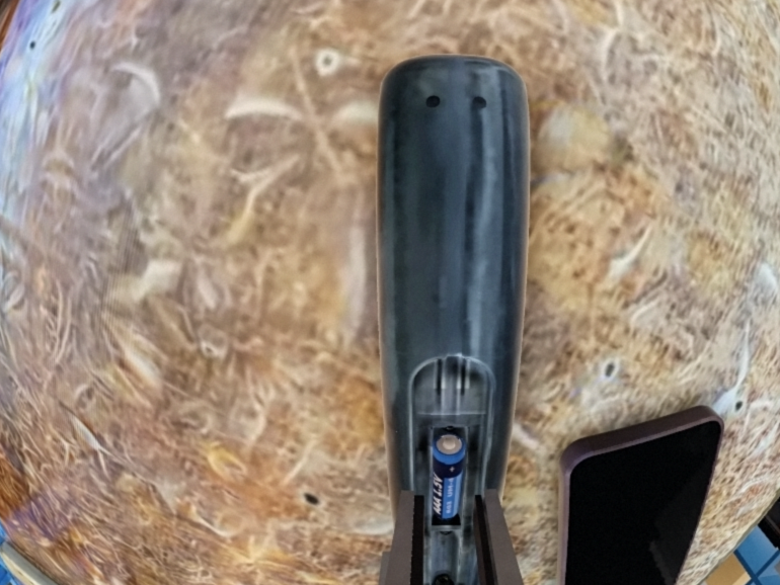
1. The black phone seen at (607, 505) — depth? Report lengths in cm.
Around 14.3 centimeters.
2. Tell me how far the end effector's fingertips are from the blue battery seen at (447, 479). Report lengths in cm.
Around 0.9 centimeters.
3. How far across, left or right, is the black phone seen at (607, 505) from the jaws? Report lengths in cm.
Right: 7.1 centimeters.
4. How far does the TCP still need to travel forward to reach the level of pixel (413, 403)? Report lengths in cm.
Around 1.5 centimeters.
5. In which direction and by how much should the end effector translate sideways to align with pixel (413, 403)? Report lengths in cm.
Left: 1.1 centimeters.
